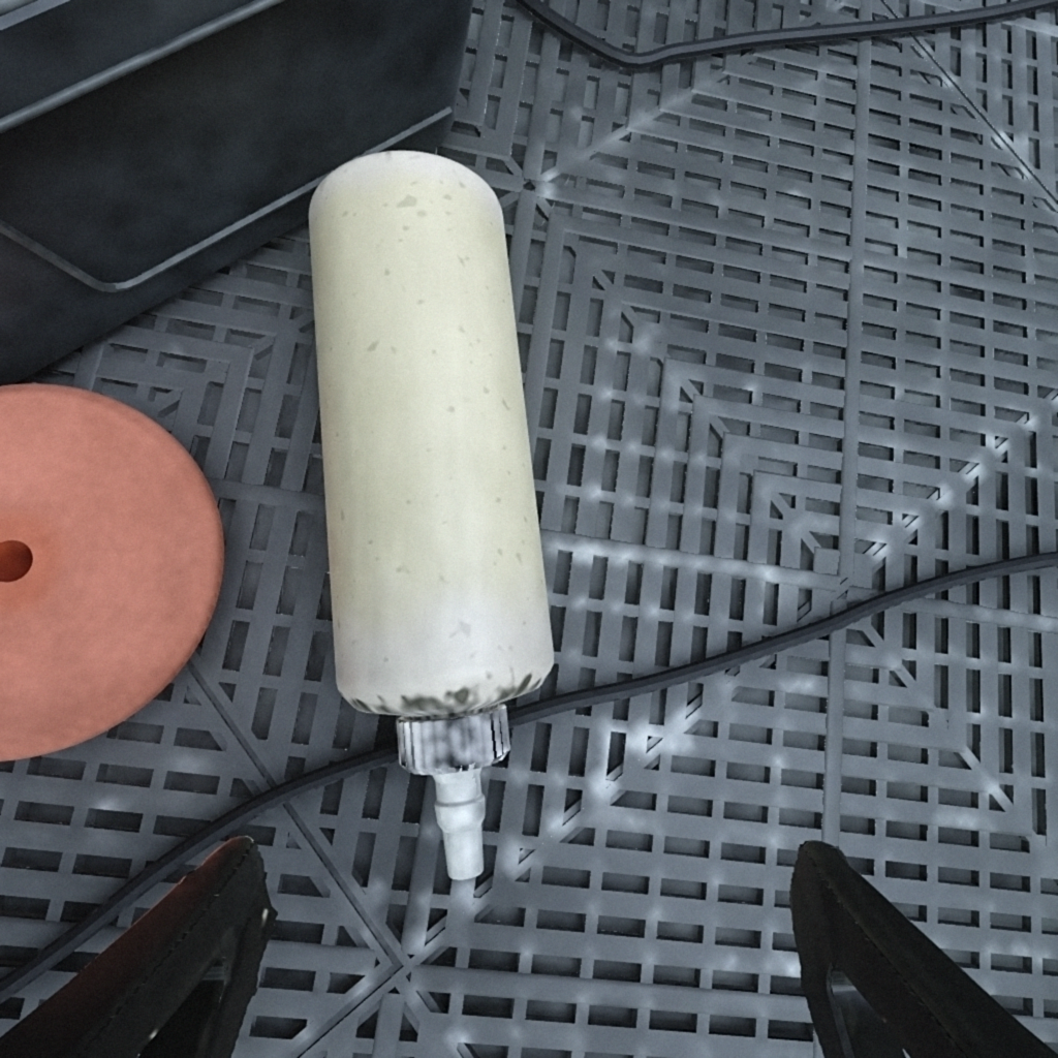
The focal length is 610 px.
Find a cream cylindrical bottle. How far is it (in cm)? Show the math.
Position in the image: (437, 472)
Endpoints: (414, 151), (451, 772)
Size in pixels = sqrt((451 - 414)**2 + (772 - 151)**2) = 622 px
True size ~ 16.8 cm
Distance from the camera = focal length * true size / size in pixels = 610 * 16.8 / 622 = 16.5 cm
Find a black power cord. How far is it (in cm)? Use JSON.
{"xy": [664, 682], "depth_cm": 20.7}
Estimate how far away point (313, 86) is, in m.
0.172
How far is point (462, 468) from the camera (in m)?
0.156
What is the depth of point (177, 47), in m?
0.129
